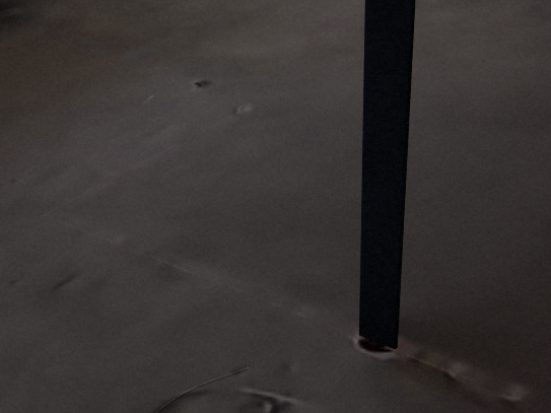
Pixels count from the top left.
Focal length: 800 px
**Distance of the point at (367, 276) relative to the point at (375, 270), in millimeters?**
approx. 16 millimeters

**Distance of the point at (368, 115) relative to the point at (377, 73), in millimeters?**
approx. 45 millimeters

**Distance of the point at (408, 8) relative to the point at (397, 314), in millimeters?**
approx. 327 millimeters

